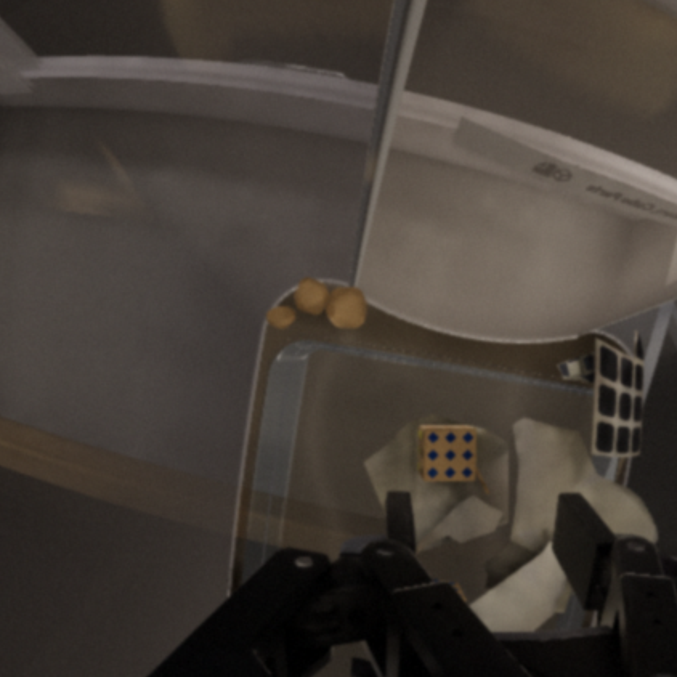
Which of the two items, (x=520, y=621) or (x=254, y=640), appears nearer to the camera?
(x=254, y=640)

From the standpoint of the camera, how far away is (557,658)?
0.244ft

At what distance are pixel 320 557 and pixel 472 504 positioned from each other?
206 millimetres

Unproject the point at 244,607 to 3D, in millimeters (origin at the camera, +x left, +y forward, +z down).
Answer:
(19, 90, 50)

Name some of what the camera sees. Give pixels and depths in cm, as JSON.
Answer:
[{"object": "crumpled paper", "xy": [472, 512], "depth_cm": 29.1}, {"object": "small cube", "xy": [451, 449], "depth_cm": 27.0}]

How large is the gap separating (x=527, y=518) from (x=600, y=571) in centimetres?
19.2

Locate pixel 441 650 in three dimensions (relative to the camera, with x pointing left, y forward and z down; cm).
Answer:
(-1.5, 7.1, 4.8)

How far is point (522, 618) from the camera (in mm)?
276

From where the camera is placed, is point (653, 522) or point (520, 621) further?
point (520, 621)

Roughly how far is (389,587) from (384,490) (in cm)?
20.5

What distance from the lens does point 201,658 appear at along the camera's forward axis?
0.244 feet

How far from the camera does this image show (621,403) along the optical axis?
0.890 ft

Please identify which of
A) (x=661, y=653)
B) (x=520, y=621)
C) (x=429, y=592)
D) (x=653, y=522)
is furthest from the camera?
(x=520, y=621)

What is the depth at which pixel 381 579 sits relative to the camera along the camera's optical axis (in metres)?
0.100

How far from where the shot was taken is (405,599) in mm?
86

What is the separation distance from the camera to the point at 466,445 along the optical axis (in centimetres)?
27.0

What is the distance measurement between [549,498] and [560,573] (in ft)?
0.162

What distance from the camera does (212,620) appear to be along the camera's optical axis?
0.085 meters
